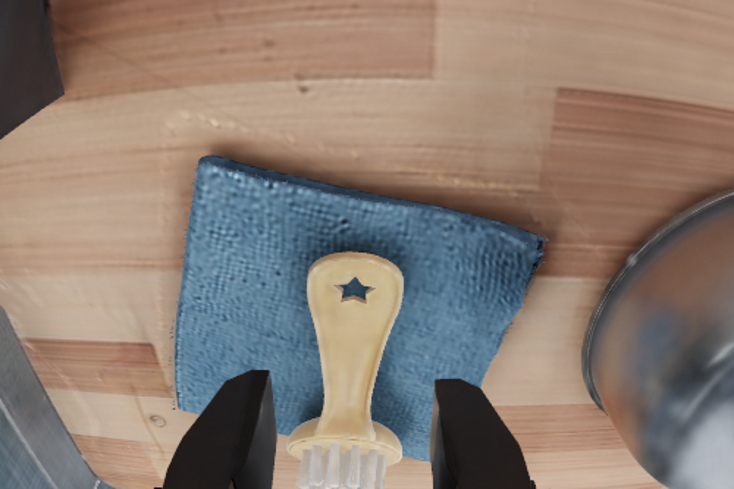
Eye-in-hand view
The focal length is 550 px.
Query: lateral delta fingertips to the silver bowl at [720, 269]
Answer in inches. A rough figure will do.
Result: right by 4
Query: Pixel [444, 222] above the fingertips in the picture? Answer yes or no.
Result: yes
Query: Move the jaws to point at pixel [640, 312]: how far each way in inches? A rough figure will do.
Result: right by 3, up by 1
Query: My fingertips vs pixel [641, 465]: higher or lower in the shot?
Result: higher
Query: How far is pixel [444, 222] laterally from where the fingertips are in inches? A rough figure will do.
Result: right by 1
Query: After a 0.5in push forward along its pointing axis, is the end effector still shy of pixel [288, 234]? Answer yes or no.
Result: yes
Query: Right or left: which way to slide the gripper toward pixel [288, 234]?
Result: left
